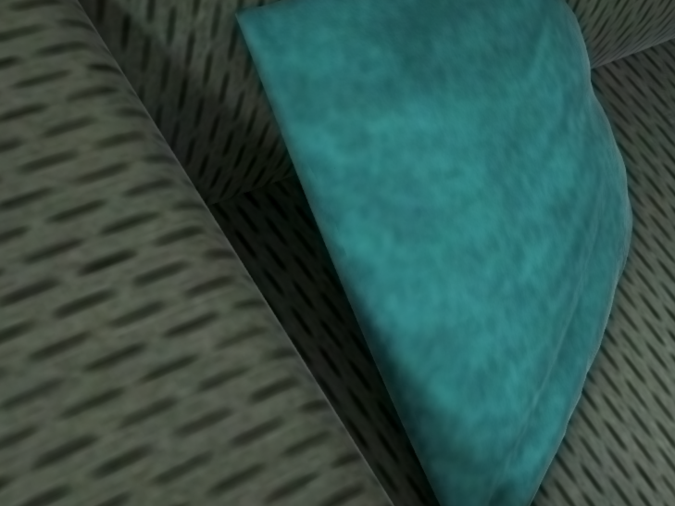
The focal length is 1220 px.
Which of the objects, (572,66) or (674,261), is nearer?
(572,66)

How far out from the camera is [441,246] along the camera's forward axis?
1.710 feet

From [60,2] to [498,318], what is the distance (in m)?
0.235

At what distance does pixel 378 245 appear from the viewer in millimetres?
509

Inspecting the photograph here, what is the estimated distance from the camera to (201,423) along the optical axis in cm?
34.3

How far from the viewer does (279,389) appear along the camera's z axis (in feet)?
1.177

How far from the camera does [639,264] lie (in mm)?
664

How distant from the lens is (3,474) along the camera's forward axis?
31.7 cm

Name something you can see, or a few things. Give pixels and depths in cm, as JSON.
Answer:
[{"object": "teal cushion", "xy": [468, 79], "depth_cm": 54.3}]

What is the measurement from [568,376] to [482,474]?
7.7 centimetres

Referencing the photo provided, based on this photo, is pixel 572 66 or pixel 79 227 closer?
pixel 79 227

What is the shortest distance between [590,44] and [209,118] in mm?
253

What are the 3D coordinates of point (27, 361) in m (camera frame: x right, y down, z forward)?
(-0.086, 0.030, 0.334)

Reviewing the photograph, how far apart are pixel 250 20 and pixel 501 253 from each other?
0.148 metres

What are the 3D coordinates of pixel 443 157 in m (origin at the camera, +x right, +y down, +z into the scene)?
(0.045, -0.041, 0.527)

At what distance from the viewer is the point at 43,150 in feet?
1.214

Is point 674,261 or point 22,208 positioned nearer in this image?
point 22,208

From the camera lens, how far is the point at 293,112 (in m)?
0.502
